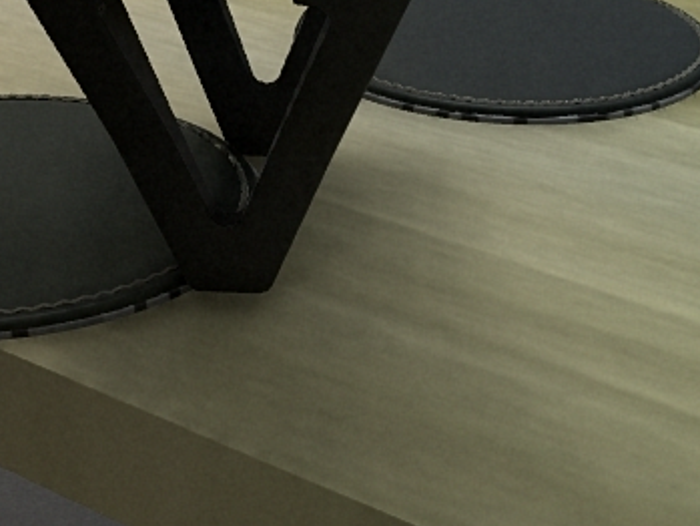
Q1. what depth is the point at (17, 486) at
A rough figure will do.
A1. Approximately 61 inches

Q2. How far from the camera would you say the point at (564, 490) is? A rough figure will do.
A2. Approximately 10 inches

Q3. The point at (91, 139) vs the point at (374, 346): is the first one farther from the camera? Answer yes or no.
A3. Yes

